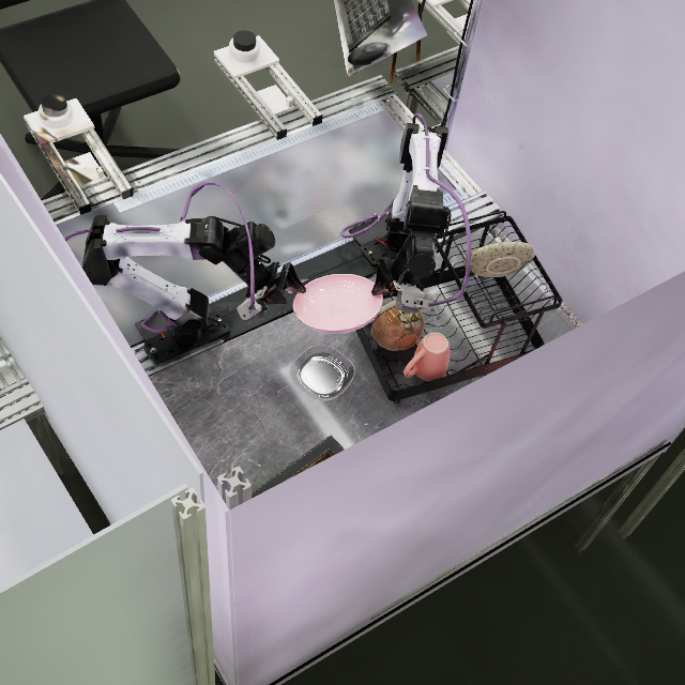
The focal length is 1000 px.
Q1. how far apart point [138, 450] and the black dish rack near [523, 314]
No need to be exact.
A1. roughly 1.0 m

Q2. How far away from the viewer does the clear dish near [318, 364] sit? No need to be exact.
A2. roughly 2.4 m

Q3. How far does the brown bowl near [392, 330] lie from the point of view of this shot? No need to be exact.
A3. roughly 2.3 m

Q4. For the log: distance between the speckled ceramic plate near [511, 262] and the pink plate near [337, 314]? No need to be exact.
A4. roughly 0.4 m

Q5. What's the distance to the speckled ceramic plate near [511, 262] from the camera position? No need to be exact.
A5. roughly 2.3 m

